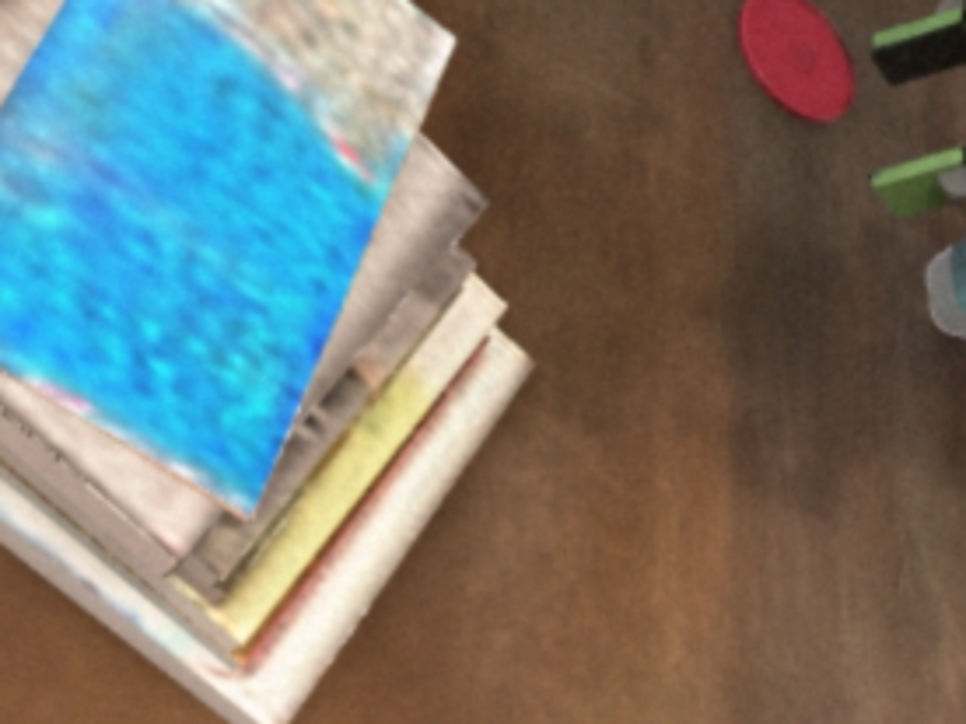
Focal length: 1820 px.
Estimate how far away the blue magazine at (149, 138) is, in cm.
69.5
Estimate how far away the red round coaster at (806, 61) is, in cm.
111.9
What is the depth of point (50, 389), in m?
0.660
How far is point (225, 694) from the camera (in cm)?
73.5
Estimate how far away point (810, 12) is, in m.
1.137
